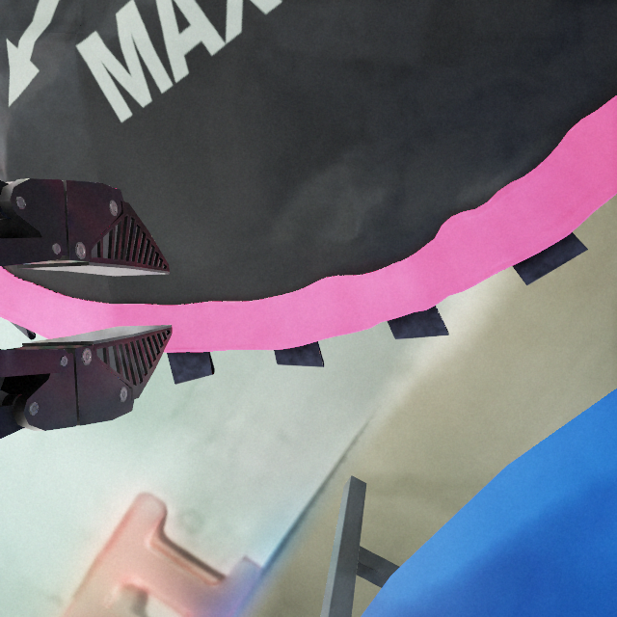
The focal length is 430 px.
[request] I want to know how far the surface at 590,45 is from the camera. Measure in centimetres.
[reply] 19.2 cm
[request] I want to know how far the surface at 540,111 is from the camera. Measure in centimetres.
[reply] 20.9 cm
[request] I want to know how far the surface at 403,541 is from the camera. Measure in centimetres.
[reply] 100.3 cm
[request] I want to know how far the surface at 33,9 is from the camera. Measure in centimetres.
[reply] 23.6 cm
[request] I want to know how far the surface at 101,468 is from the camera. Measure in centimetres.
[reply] 113.0 cm
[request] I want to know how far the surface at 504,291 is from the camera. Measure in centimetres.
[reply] 74.7 cm
